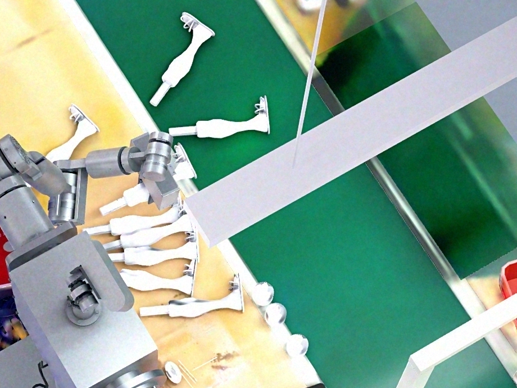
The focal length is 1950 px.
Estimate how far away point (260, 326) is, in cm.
438.8
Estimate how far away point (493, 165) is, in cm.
453.5
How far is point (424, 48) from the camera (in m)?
4.629
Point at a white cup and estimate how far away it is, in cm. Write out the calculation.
Pixel: (172, 372)
Opposite edges: (167, 361), (178, 382)
Apparent span = √((178 - 167)² + (382 - 361)²) = 24 px
Actual span ≈ 5.2 cm
Distance from the camera = focal length · actual span / apparent span = 1950 · 5.2 / 24 = 422.5 cm
